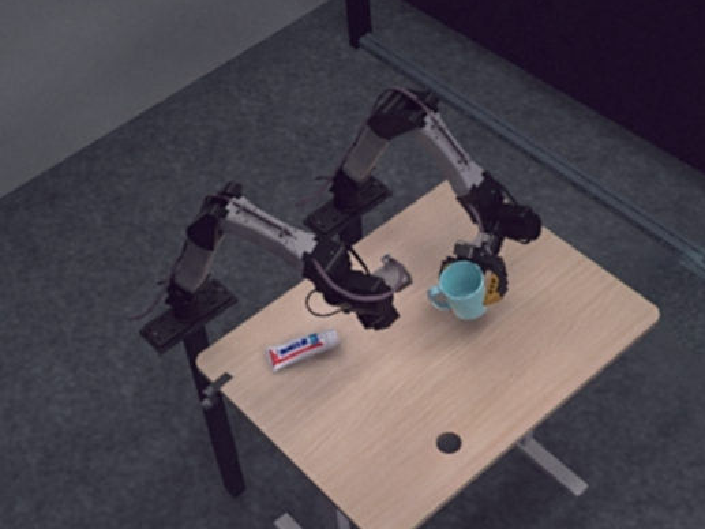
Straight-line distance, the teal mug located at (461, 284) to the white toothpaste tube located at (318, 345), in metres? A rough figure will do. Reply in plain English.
Looks like 0.3 m.
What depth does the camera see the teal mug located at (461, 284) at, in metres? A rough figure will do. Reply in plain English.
Somewhere near 2.4 m.
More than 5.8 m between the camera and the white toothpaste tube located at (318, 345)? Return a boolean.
false
